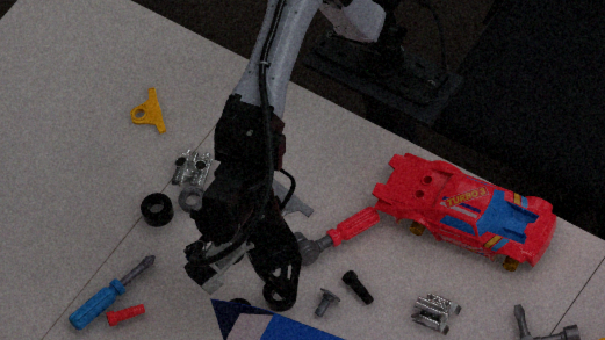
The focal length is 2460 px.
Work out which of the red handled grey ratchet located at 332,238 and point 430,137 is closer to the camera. The red handled grey ratchet located at 332,238.
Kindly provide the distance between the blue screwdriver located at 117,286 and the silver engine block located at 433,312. About 0.44 meters.
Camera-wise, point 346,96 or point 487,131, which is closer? Point 487,131.
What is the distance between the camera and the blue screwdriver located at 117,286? About 3.43 meters.
